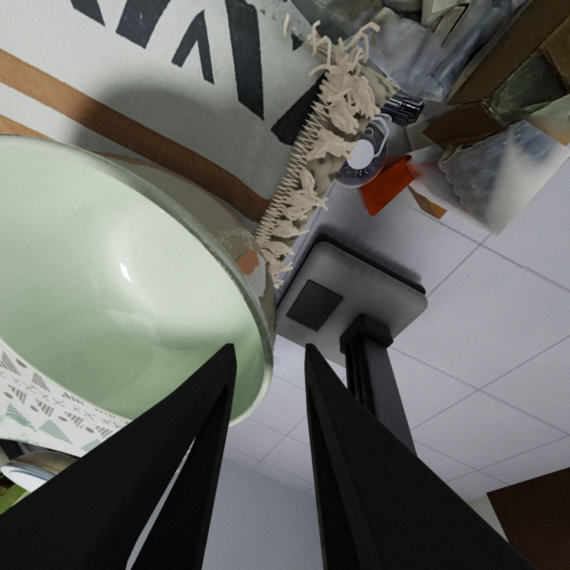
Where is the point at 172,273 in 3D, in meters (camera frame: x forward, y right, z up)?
(0.155, -0.079, 0.008)

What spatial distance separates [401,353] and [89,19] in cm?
135.7

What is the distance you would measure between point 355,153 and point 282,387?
1.40 meters

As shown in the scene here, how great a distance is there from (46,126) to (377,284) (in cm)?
80.6

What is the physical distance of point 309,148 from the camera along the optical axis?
4.72 inches

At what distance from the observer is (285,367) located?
138.1cm

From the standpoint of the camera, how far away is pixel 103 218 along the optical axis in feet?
0.43

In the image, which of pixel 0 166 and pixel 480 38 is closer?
pixel 0 166

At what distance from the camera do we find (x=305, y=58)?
99mm

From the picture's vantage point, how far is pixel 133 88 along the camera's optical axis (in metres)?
0.11

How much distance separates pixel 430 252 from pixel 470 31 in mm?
660

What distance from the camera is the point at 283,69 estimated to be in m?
0.10

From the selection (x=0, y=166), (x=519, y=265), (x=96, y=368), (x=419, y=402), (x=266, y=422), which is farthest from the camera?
(x=266, y=422)

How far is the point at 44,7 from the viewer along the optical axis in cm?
10.0

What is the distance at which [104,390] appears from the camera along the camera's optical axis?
0.456 feet

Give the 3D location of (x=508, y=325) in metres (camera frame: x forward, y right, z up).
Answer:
(0.977, 0.988, -0.178)

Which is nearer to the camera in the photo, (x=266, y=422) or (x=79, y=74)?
(x=79, y=74)
